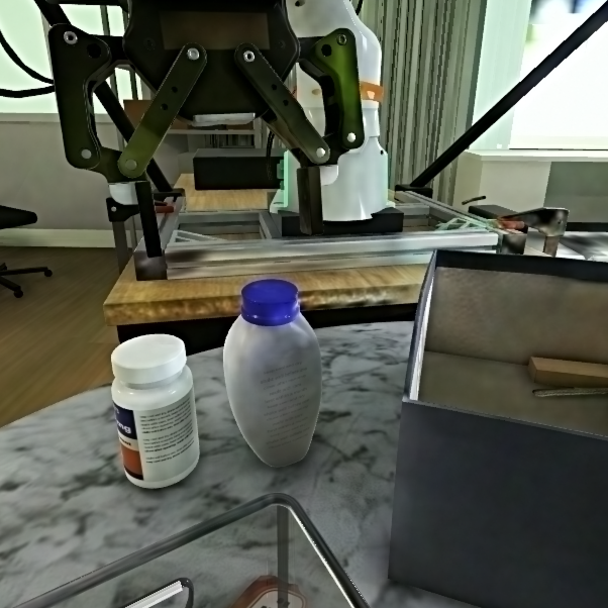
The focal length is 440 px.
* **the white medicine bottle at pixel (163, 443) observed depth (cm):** 30
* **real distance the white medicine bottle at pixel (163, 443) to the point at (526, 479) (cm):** 22
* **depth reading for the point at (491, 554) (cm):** 23
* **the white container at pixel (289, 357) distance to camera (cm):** 30
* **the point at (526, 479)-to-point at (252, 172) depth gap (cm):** 102
